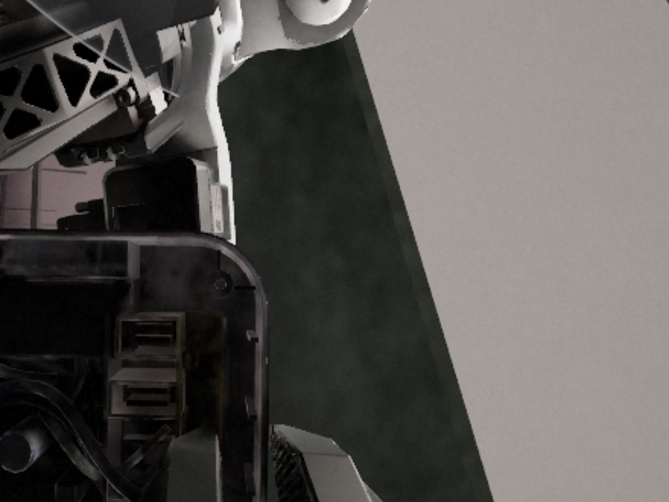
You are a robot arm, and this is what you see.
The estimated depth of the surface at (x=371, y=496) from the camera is 7.1 cm.
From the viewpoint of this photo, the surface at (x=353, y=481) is 6.4 cm away.
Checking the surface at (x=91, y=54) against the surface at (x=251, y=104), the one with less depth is the surface at (x=91, y=54).
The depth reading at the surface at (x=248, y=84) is 80.1 cm.
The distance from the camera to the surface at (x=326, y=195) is 57.8 cm.
